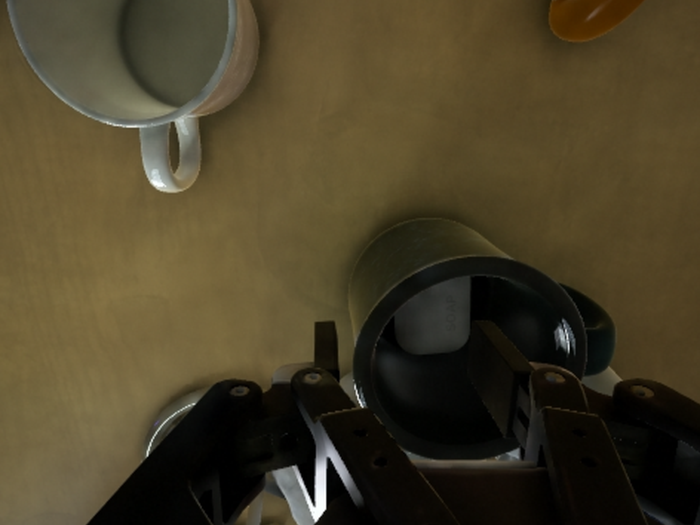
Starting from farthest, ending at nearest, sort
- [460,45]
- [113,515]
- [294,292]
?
[294,292] → [460,45] → [113,515]

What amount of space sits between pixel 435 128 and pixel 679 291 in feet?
0.624

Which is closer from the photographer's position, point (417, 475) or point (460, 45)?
point (417, 475)

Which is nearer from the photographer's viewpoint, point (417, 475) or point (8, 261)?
point (417, 475)

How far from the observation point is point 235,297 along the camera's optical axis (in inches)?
11.37

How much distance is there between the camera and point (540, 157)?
27.6 cm

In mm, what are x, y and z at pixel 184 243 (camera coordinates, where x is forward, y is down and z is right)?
(275, -11, -100)

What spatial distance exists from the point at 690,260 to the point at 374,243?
0.647ft

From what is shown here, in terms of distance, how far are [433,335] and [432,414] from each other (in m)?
0.050

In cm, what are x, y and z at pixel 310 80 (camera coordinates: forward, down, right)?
(25.1, -9.9, -2.2)

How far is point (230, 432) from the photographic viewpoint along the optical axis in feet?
0.333

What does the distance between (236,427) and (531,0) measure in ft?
0.835

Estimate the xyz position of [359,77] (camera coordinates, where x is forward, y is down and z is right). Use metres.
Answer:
(0.253, -0.100, 0.005)

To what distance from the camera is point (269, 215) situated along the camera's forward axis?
0.273 m

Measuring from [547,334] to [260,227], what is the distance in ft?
0.535

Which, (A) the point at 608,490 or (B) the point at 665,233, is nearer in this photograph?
(A) the point at 608,490

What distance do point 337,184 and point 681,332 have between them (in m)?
0.245

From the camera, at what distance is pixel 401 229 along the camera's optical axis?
0.267 m

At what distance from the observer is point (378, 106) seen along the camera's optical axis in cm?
25.8

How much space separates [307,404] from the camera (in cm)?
10.8

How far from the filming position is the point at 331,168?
10.53 inches

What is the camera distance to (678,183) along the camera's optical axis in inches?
11.31

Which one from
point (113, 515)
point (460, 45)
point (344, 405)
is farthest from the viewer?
point (460, 45)
